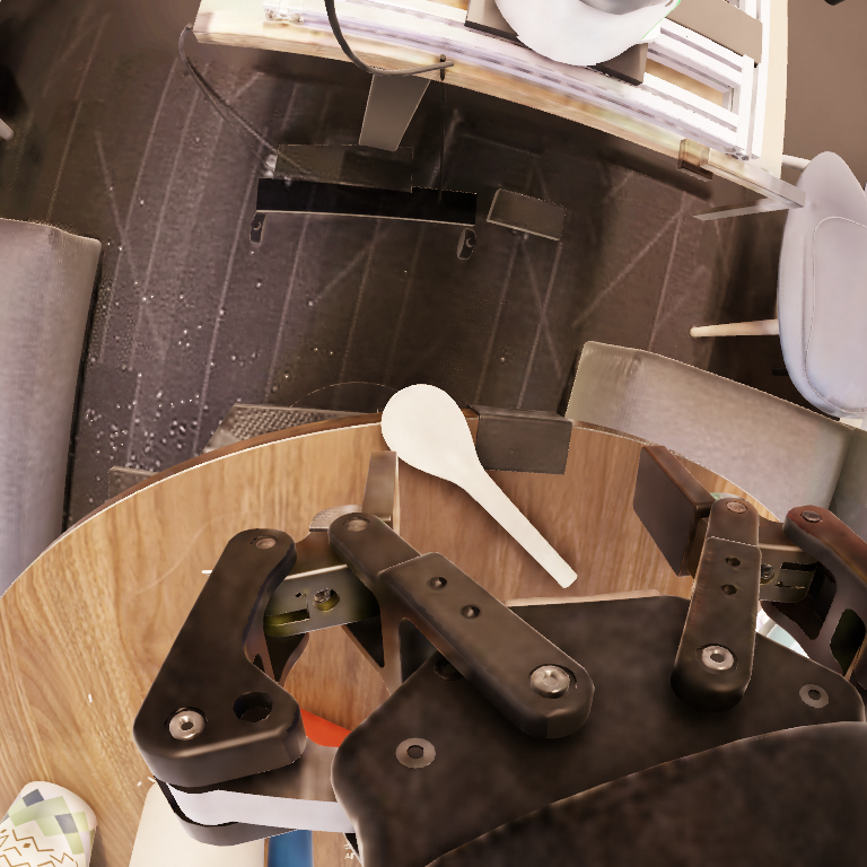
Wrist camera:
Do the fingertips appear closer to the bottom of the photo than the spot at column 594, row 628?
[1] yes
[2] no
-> [2]
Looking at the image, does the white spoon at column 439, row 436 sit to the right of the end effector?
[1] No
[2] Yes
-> [1]
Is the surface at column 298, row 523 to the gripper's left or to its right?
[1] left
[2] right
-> [1]
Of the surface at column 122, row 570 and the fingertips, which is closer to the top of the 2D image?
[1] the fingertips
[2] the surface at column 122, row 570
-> [1]
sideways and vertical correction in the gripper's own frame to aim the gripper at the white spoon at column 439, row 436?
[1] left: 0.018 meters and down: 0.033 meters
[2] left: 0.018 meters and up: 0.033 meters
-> [1]
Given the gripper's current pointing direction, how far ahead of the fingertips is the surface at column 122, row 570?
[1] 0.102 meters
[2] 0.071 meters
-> [2]
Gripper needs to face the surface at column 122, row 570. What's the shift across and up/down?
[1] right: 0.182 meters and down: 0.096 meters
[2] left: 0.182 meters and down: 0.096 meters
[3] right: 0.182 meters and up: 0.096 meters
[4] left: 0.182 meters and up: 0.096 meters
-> [2]
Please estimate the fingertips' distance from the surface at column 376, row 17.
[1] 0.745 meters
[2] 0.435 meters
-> [2]
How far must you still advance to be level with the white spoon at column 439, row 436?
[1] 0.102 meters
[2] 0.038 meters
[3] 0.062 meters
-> [1]
